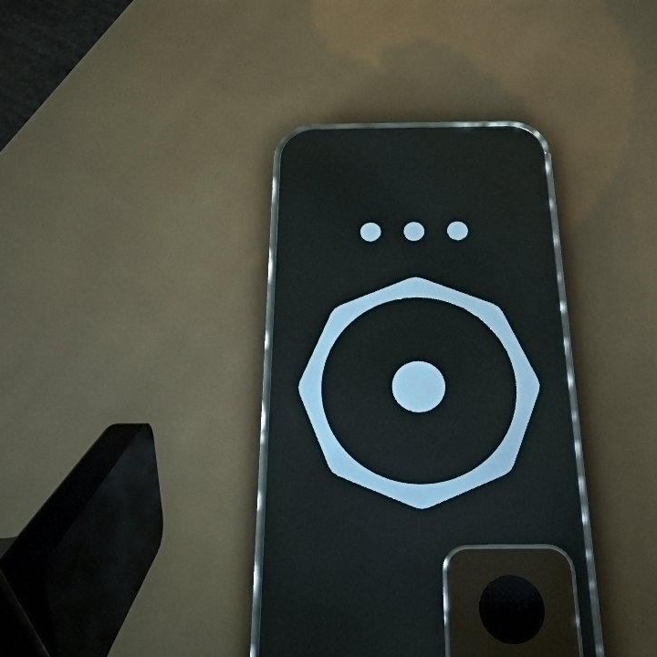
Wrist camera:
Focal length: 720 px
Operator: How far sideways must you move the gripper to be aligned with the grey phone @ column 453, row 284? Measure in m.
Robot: The left-right offset of the grey phone @ column 453, row 284 with respect to the end effector is 0.011 metres right.
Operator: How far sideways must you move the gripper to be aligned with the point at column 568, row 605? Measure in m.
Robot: The left-right offset of the point at column 568, row 605 with respect to the end effector is 0.033 metres right.
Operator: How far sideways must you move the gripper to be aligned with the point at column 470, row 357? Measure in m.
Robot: The left-right offset of the point at column 470, row 357 with respect to the end effector is 0.014 metres right.
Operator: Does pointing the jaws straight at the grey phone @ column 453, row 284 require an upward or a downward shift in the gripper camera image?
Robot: The gripper, to aim squarely at the grey phone @ column 453, row 284, must move in the image up.
